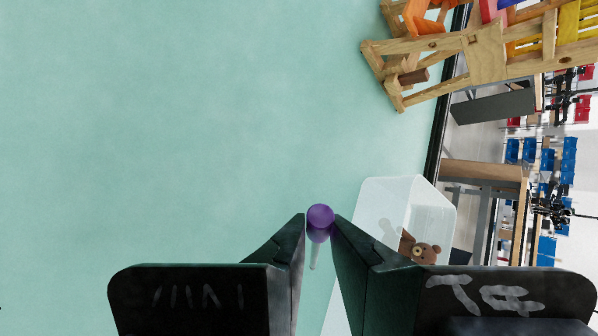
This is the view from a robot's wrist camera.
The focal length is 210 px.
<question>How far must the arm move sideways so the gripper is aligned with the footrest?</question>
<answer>I'd say 11.3 cm right.</answer>
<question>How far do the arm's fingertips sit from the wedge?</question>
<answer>Roughly 23.8 cm.</answer>
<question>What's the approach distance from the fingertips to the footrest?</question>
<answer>15.7 cm or so.</answer>
